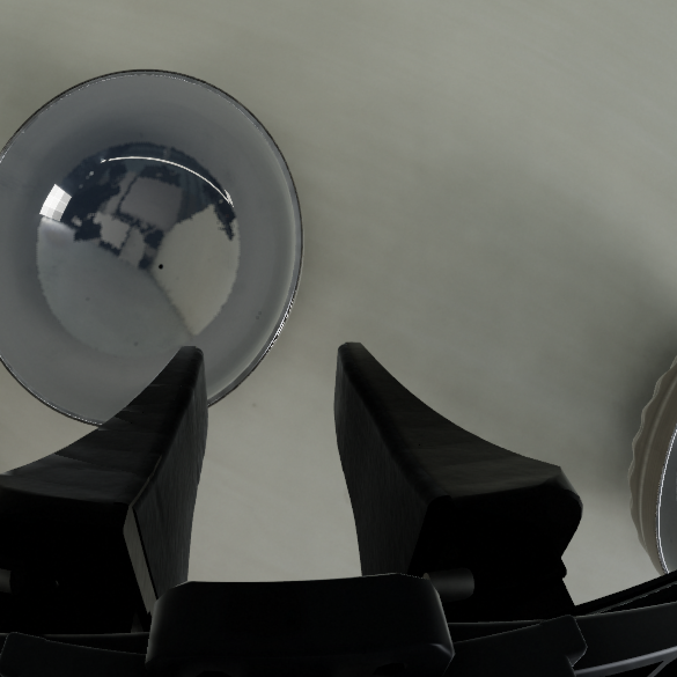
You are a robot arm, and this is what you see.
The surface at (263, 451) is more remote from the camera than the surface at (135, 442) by 17.5 cm.
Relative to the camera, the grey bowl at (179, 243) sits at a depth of 23.5 cm.
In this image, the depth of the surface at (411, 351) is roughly 25.0 cm.
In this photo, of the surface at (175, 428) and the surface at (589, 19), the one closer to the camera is the surface at (175, 428).
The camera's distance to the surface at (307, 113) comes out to 24.4 cm.
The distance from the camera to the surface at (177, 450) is 8.6 cm.
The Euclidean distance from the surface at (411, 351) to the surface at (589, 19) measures 22.1 cm.
